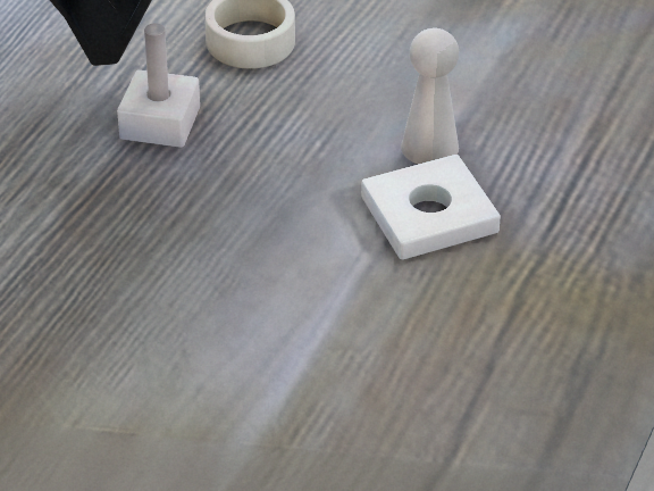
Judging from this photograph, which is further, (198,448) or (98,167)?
(98,167)

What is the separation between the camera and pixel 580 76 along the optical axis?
0.93 metres

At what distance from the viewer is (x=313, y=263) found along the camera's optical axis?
2.741ft

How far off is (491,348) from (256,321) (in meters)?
0.09

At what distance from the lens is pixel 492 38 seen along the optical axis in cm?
94.8

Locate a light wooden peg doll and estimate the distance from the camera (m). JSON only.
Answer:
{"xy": [436, 103], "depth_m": 0.864}

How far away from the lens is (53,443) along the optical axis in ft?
2.50

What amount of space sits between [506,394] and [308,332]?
0.269 feet

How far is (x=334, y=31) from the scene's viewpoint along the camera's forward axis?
0.95 m

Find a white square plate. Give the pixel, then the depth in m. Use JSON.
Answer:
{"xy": [475, 217], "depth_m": 0.842}

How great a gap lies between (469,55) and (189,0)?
13.5cm

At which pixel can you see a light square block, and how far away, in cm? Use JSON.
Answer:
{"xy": [151, 126], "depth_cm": 88.4}

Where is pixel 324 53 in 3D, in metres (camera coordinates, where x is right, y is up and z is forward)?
(-0.001, 0.086, 0.938)

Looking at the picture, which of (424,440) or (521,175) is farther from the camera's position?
(521,175)

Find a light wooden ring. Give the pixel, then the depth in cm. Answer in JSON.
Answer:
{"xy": [262, 57], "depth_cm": 92.6}

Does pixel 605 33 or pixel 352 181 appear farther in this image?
pixel 605 33

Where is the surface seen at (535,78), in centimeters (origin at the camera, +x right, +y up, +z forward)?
(9.3, 7.4, 92.5)

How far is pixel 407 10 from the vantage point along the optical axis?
963 mm

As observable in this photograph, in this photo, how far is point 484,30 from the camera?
3.124ft

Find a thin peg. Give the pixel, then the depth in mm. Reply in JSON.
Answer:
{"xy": [158, 38], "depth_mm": 867}

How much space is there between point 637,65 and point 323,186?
0.16 m

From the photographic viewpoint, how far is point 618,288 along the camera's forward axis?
825 mm
